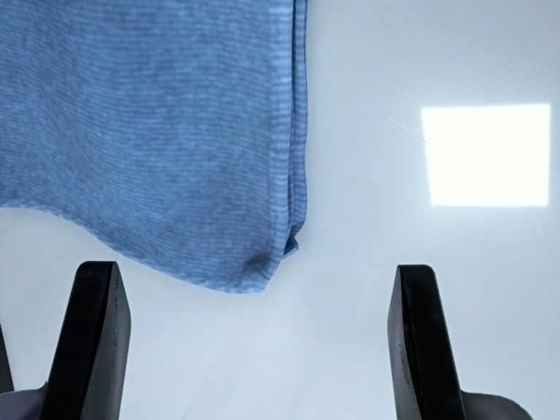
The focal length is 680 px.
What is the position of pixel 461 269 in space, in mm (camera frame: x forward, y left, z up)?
(223, -60, -20)

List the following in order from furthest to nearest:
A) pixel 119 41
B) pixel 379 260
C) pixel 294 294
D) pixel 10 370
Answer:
pixel 10 370 > pixel 294 294 > pixel 379 260 > pixel 119 41

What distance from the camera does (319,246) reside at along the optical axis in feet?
0.785

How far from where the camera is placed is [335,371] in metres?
0.289

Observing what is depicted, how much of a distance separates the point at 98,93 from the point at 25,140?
6.2cm

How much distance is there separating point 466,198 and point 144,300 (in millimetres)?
160

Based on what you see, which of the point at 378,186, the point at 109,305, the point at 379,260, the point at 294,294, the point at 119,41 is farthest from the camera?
the point at 294,294

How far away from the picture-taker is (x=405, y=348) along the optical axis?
115mm

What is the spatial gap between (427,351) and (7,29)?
0.167 m

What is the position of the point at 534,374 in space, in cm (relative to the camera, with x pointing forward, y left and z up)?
(24.6, -9.3, -6.0)

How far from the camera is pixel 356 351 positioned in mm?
274

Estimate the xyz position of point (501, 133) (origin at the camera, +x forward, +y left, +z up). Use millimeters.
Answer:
(185, -61, 21)

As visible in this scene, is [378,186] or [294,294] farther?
[294,294]

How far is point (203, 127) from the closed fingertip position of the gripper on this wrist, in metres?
0.080

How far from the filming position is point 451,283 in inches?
9.02

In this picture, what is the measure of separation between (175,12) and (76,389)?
111 mm

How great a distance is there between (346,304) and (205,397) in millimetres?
125

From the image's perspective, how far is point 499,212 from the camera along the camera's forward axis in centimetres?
20.3

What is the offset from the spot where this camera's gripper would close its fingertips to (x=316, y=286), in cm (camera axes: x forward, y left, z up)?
(11.6, -1.8, -1.5)

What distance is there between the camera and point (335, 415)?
12.31 inches

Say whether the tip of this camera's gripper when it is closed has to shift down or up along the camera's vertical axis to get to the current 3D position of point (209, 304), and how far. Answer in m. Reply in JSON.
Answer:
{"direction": "down", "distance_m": 0.027}

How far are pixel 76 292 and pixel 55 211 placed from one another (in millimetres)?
151

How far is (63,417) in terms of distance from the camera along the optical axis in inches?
4.17

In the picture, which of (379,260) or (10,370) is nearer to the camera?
(379,260)

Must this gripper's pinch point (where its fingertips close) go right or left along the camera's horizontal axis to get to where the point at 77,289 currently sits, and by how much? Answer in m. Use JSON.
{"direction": "left", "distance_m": 0.033}

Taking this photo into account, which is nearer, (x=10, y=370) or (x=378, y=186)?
(x=378, y=186)

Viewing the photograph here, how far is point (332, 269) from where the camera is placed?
0.804 feet
